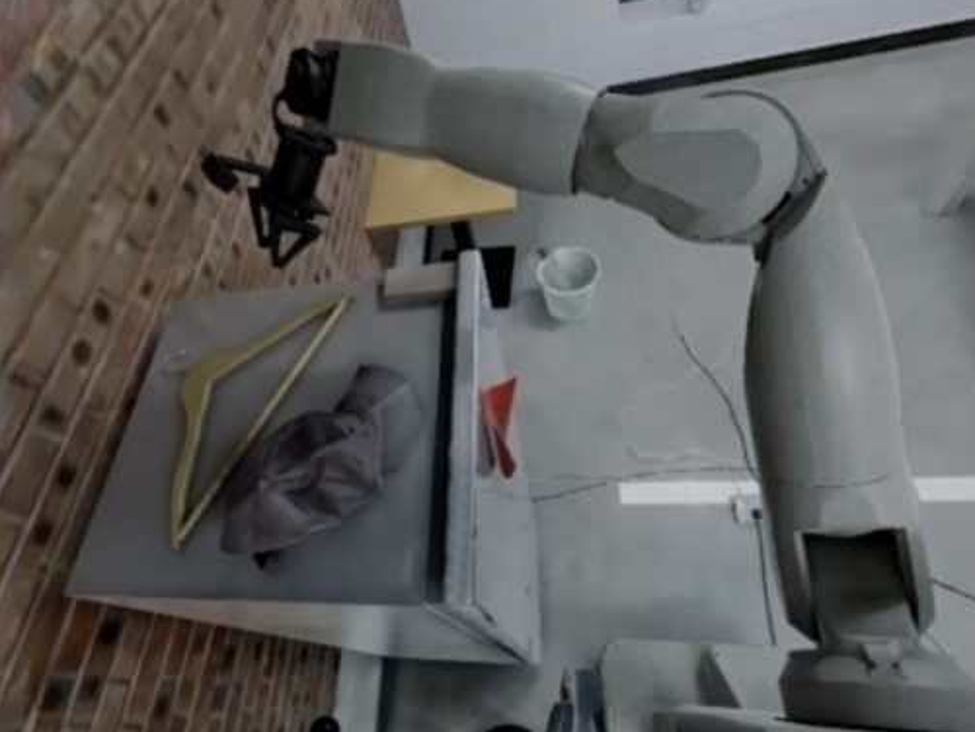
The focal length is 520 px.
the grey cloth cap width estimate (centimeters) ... 12.6
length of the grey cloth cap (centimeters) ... 28.9
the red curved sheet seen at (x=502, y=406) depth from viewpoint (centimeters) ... 79.4
